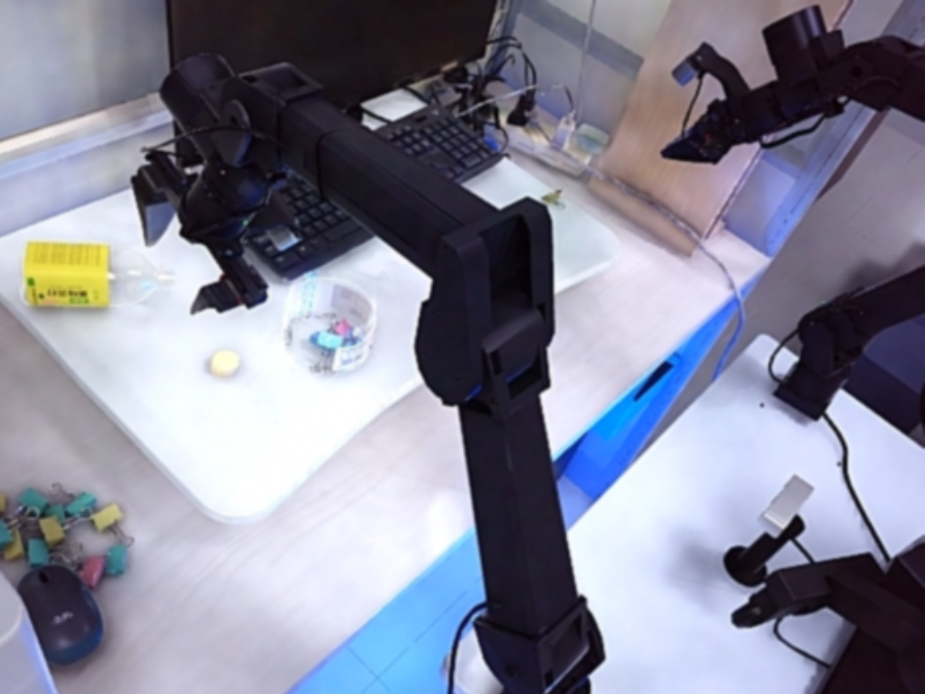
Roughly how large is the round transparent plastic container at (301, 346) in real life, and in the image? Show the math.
Actual size ~ 11.9 cm
Opposite edges: (322, 374), (335, 269)
Size in pixels = sqrt((335 - 322)**2 + (374 - 269)**2) = 106 px
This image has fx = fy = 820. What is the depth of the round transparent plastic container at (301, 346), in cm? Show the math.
Distance = focal length * actual size / size in pixels = 820 * 11.9 / 106 = 92.1 cm
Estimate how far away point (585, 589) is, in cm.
83.8
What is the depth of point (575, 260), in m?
1.119
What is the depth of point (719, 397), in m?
1.064
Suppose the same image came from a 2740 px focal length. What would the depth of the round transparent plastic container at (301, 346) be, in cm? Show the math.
Distance = focal length * actual size / size in pixels = 2740 * 11.9 / 106 = 307.6 cm
